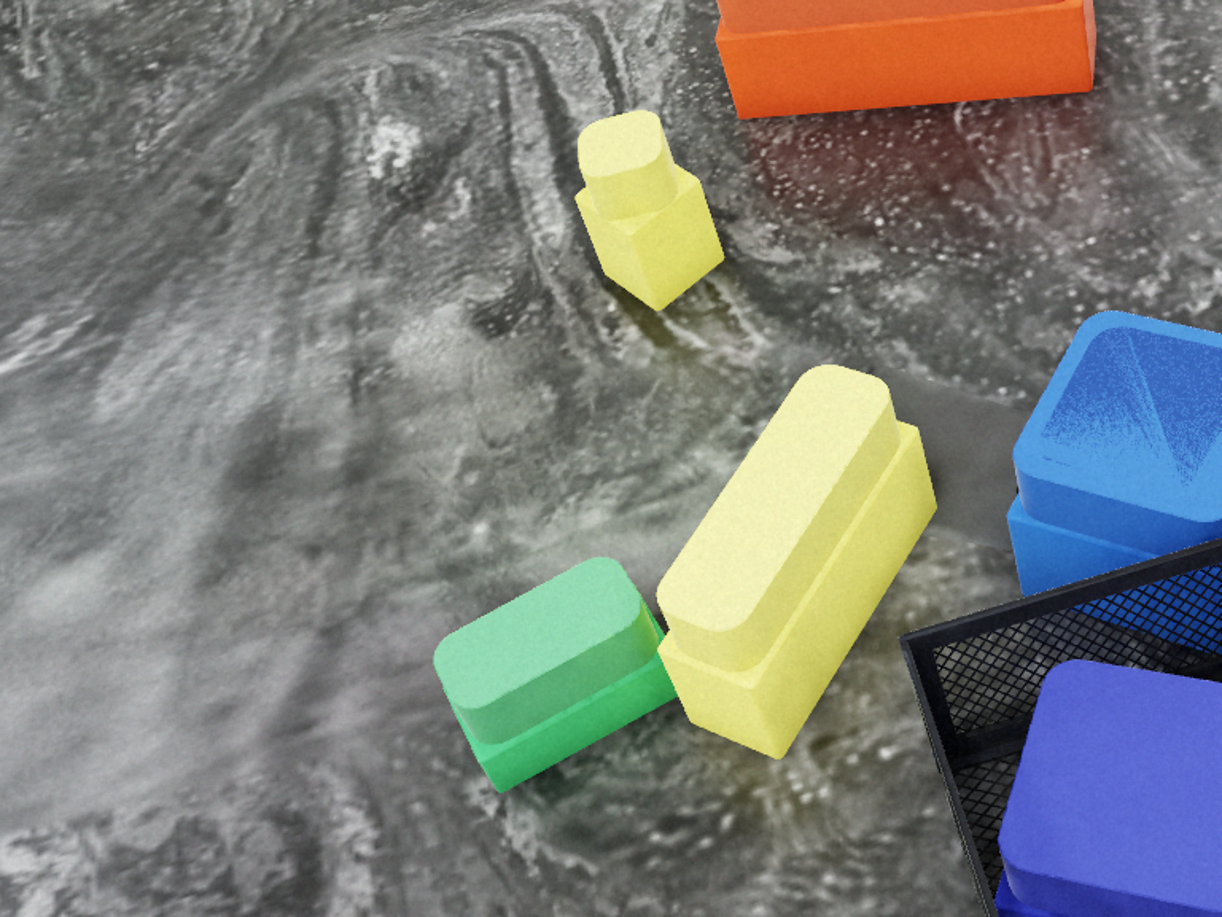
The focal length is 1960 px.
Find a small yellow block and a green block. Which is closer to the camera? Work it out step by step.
Small yellow block: at (670, 226), depth ≈ 65.1 cm
Green block: at (492, 667), depth ≈ 54.5 cm
Compare the depths: 54.5 < 65.1
Answer: green block
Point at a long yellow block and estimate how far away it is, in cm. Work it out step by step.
Pixel: (823, 478)
Endpoints: (690, 720), (890, 396)
Size in the image = sqrt((890 - 690)^2 + (720 - 396)^2) = 381 px
True size ≈ 10.7 cm
Distance from the camera = focal length * true size / size in the image = 1960 * 10.7 / 381 = 55.0 cm
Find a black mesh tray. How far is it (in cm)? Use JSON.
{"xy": [925, 680], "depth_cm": 50.3}
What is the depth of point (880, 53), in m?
0.683
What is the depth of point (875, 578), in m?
0.563
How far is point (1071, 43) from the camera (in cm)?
66.4
